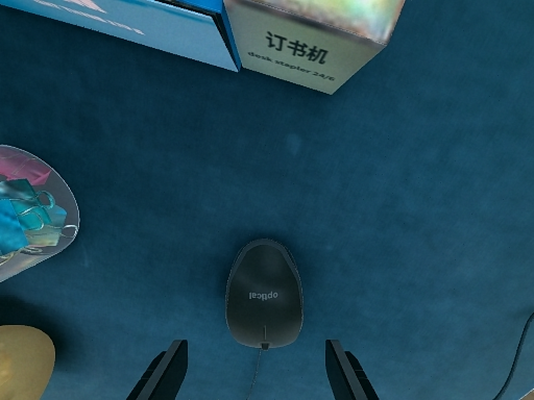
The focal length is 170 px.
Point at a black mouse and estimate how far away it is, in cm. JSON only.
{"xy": [250, 283], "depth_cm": 12.3}
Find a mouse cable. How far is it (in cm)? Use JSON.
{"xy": [511, 375], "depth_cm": 14.9}
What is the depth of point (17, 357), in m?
0.137
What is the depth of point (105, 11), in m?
0.081
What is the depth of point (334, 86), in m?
0.104
